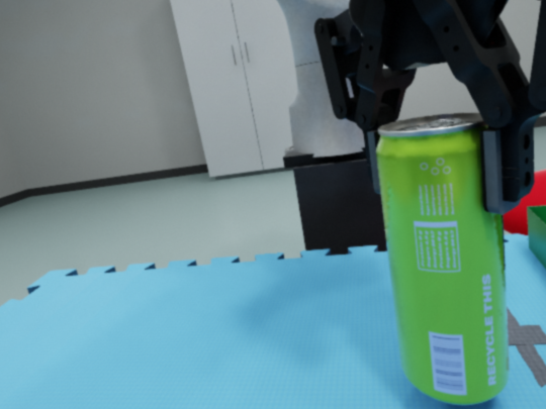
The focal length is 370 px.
Relative to the spot at pixel 389,30, how far back does the spot at pixel 128,382 sit? [meters] Just the number.
=> 0.129
I'm checking: the spot at pixel 317,99 further than 1 metre from the camera? True or false?
=> False.
distance the spot at pixel 369,398 and the green can at 429,279
[meters] Just the number.
=> 0.103
How much farther from the camera is the spot at pixel 54,283 than the green can at 429,279? [meters] Just the number.
=> 0.332
Compute the depth of the spot at pixel 369,398 in camera coordinates. [meters] Just the number.
=> 0.235
need distance the spot at pixel 317,99 to the spot at pixel 535,208
[meters] Just the number.
=> 0.319
How long would a straight line from the spot at pixel 128,382 to the spot at pixel 389,30 be? [meters] Just the number.
=> 0.294
